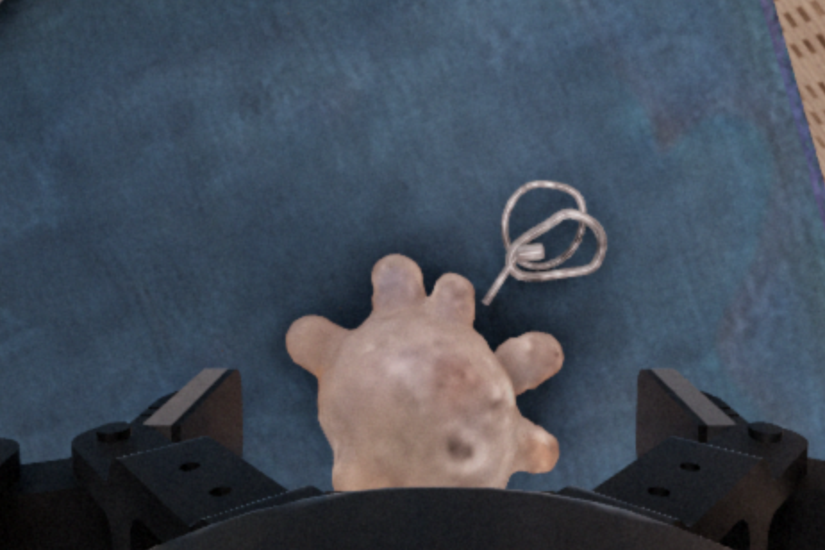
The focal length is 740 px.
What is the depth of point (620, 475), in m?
0.089
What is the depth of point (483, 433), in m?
0.199
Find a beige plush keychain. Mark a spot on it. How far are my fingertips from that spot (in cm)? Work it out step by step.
Where the fingertips would meet: at (439, 404), depth ≈ 16.6 cm
Beige plush keychain: at (386, 427), depth ≈ 19.8 cm
Ahead = object depth − fingertip depth = 19.8 − 16.6 = 3.2 cm
Right of the fingertips ≈ -1.4 cm
Down from the fingertips ≈ 1.4 cm
Distance = √(ahead² + right² + down²) = √(3.2² + (-1.4)² + 1.4²) = 3.8 cm
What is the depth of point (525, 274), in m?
0.234
